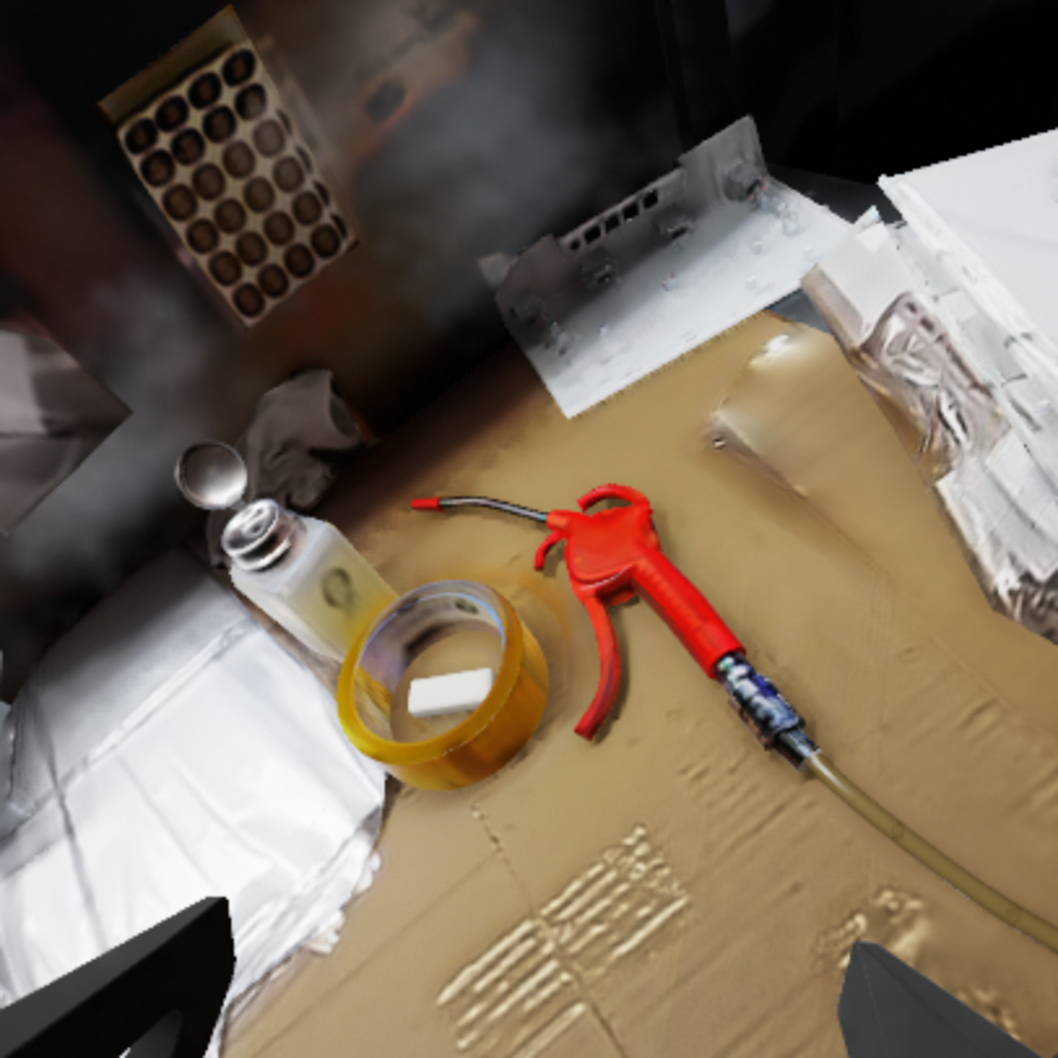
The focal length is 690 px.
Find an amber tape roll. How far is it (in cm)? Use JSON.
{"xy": [365, 692], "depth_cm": 37.4}
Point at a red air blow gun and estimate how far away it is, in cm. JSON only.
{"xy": [635, 554], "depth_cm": 35.5}
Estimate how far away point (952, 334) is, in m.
0.320
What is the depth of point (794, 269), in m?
0.461
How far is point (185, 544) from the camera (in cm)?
52.1
